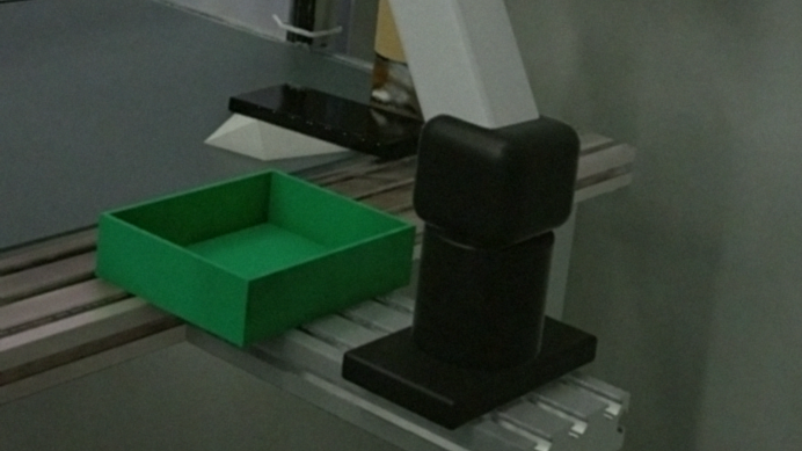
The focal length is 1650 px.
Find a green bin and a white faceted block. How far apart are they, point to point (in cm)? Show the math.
Green bin: at (248, 228), depth: about 95.9 cm
White faceted block: at (268, 144), depth: about 108.3 cm
Offset in the image plane: about 4.1 cm
Depth offset = 108.3 - 95.9 = 12.4 cm
Straight-line distance = sqrt(offset in the image plane^2 + depth offset^2) = sqrt(4.1^2 + 12.4^2) = 13.1 cm
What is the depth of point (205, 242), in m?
0.931
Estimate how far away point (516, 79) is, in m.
0.789
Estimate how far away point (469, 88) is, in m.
0.771
